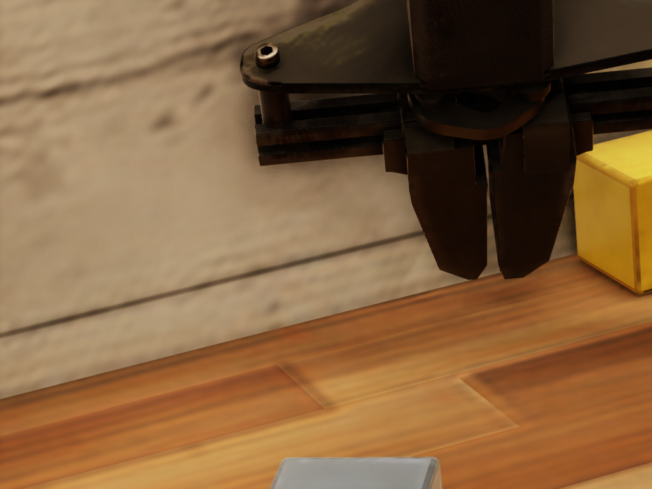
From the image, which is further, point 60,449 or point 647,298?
point 647,298

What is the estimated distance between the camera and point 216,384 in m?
0.584

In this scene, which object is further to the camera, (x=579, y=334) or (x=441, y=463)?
(x=579, y=334)

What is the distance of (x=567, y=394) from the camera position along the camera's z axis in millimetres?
562

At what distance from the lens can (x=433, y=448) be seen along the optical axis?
0.544 metres

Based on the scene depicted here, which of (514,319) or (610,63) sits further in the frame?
(514,319)

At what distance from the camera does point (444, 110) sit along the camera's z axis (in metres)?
0.555

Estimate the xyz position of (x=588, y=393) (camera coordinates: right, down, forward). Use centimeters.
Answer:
(5.6, 3.2, 56.2)

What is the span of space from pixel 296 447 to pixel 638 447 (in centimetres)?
7.1

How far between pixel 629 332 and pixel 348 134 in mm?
79

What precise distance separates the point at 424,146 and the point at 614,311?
71mm

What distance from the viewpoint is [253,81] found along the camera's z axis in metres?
0.555

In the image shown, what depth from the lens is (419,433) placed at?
0.551 m

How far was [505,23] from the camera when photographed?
1.761 feet

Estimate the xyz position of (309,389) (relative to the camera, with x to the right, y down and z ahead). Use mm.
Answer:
(-4, 32, 577)

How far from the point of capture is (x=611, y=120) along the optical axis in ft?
1.876

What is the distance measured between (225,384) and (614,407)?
0.088 metres

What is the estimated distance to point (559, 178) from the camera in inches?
22.54

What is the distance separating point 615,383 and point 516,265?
4.3 centimetres

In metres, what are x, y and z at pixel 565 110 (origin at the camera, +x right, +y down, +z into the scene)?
(0.051, -0.028, 0.560)

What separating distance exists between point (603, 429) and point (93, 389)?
0.117 metres
